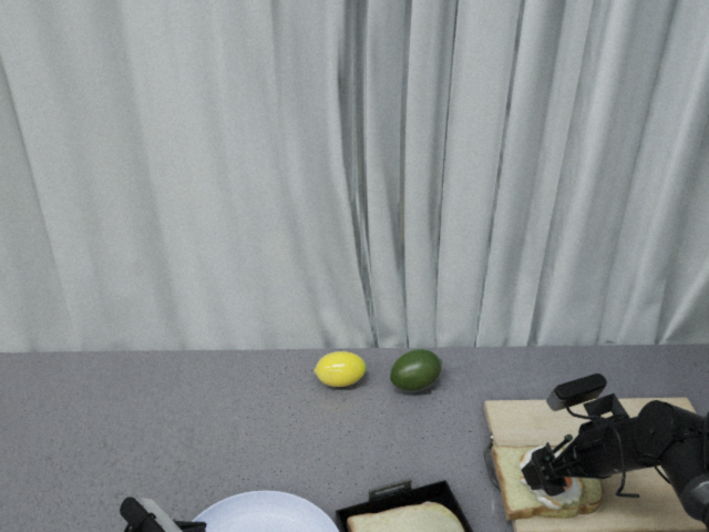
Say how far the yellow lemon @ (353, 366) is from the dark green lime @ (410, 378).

A straight line from the yellow lemon @ (353, 366) to the dark green lime @ (410, 378) would be 92 millimetres long.

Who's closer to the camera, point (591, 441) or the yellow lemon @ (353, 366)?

Measured from the camera, the closer of point (591, 441) and the yellow lemon @ (353, 366) is point (591, 441).

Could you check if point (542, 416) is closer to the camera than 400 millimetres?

no

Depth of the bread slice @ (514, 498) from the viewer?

The bread slice @ (514, 498) appears at a camera distance of 923 millimetres.

